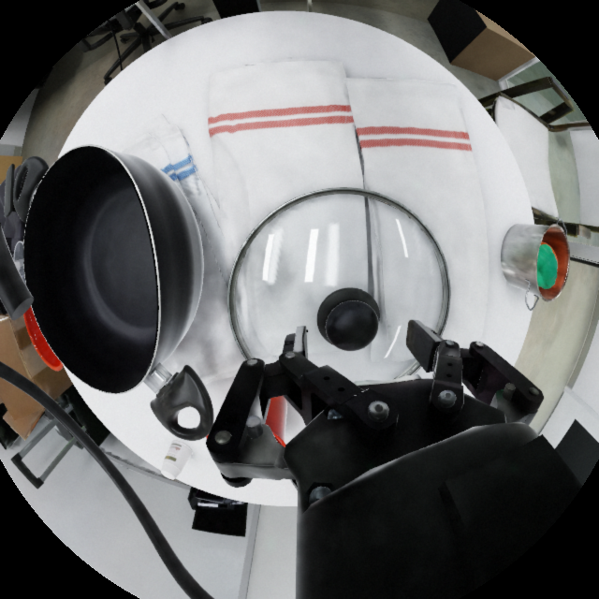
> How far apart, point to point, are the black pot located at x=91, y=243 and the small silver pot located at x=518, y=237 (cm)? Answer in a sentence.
It comes to 55.6 cm.
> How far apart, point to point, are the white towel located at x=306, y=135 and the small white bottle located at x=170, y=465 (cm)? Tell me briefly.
Estimated: 49.7 cm.
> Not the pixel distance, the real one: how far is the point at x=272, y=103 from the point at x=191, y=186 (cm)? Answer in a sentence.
It's about 12.4 cm.
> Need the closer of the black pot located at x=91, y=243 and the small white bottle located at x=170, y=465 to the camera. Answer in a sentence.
The black pot is closest.
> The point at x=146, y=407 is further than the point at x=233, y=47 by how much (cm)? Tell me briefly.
15.2 cm behind.
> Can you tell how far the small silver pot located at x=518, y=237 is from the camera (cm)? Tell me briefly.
Somewhere near 18.5 cm.
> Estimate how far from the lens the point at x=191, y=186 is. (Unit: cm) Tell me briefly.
About 21.2 cm from the camera.
